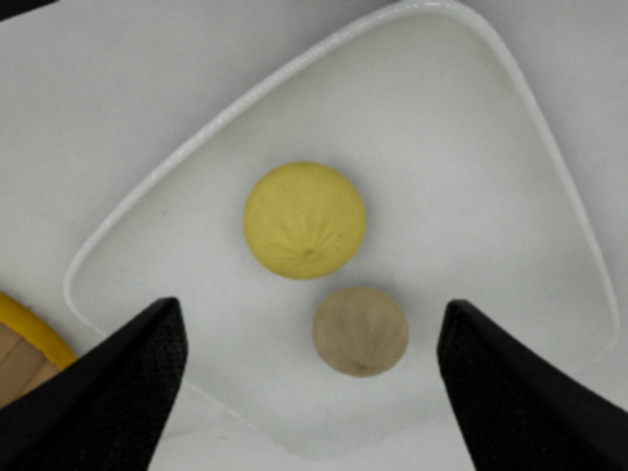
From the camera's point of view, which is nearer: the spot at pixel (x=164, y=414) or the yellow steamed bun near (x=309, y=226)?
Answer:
spot at pixel (x=164, y=414)
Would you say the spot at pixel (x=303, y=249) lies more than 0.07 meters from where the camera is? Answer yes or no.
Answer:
Yes
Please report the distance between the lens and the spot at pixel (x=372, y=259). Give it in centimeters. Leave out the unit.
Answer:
19.4
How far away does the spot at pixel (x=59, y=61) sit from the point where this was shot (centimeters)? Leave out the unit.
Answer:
14.8
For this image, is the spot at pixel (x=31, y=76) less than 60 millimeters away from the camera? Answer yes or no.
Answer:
No
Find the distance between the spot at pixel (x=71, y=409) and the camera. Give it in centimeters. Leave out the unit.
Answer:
6.1
